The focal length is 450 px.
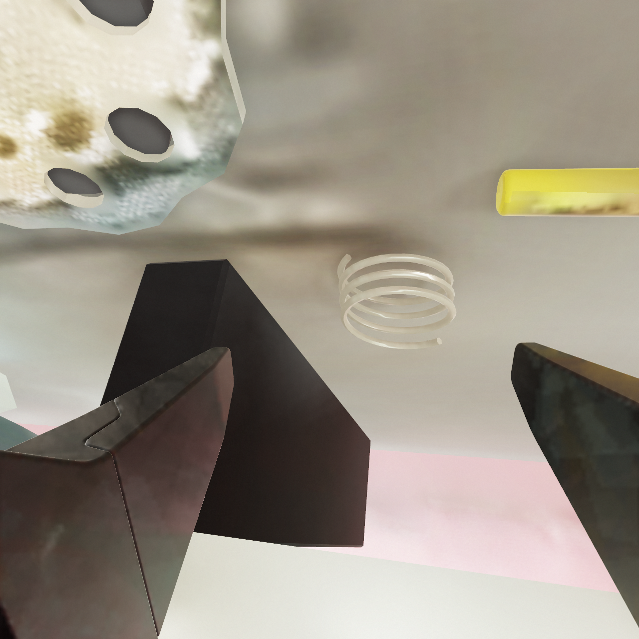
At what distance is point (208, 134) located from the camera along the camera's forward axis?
102 millimetres

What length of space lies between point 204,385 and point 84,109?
67 millimetres

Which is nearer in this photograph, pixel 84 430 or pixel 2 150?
pixel 84 430

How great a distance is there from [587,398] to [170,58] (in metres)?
0.100

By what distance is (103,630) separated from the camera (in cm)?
5.8

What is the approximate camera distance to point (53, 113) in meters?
0.102

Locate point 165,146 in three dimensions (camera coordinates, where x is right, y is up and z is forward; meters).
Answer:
(-0.038, 0.042, 0.110)

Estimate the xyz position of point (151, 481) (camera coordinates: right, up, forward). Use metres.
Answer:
(-0.026, -0.025, 0.069)

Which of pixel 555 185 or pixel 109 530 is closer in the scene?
pixel 109 530

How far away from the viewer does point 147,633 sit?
0.070 m

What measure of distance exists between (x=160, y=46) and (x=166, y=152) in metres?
0.031

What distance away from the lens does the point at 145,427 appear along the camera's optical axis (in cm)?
6.7

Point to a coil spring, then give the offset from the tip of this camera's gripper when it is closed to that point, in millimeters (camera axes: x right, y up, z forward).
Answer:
(446,284), offset (30, 23, 40)

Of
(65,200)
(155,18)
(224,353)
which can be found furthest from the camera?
(65,200)

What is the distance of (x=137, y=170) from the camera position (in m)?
0.116

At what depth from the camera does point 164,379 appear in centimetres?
8.6

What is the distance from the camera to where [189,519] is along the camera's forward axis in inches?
3.31

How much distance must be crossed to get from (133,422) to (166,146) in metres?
0.073
